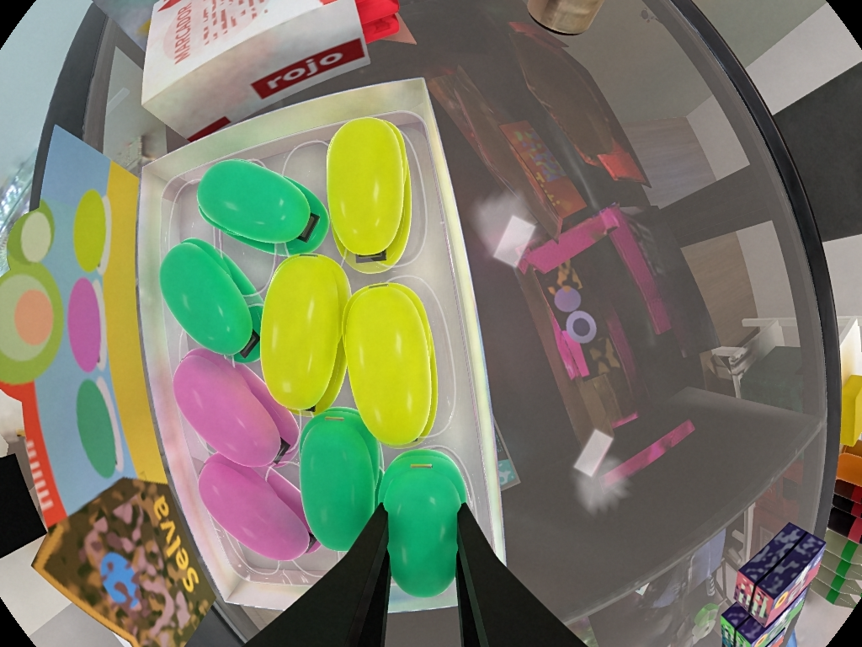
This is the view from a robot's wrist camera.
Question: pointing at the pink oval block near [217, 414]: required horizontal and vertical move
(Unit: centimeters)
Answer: To face the pink oval block near [217, 414] head-on, the hand should translate 7.1 centimetres left and 3.3 centimetres up.

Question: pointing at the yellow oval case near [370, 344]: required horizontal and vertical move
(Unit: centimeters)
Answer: To face the yellow oval case near [370, 344] head-on, the hand should translate 1.6 centimetres left and 5.6 centimetres up.

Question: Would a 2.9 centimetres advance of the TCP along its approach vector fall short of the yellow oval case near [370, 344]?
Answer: No

